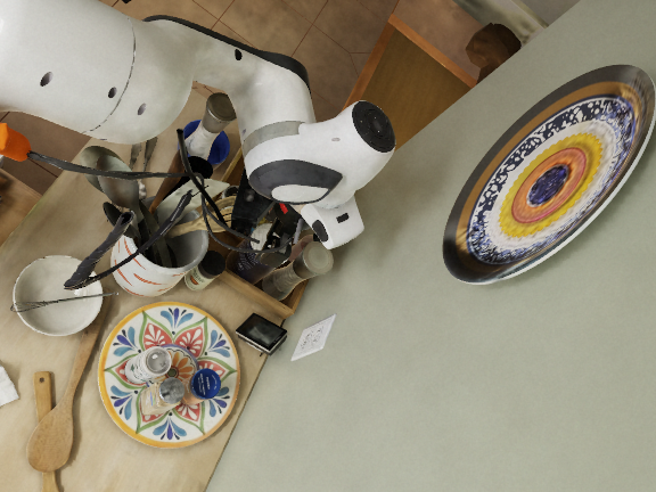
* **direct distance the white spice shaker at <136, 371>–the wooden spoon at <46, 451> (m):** 0.19
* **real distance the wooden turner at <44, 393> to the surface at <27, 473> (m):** 0.13
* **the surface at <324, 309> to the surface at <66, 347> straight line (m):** 0.46
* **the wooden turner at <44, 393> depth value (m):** 0.96
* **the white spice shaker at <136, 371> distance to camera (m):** 0.98
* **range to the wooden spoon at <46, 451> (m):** 0.92
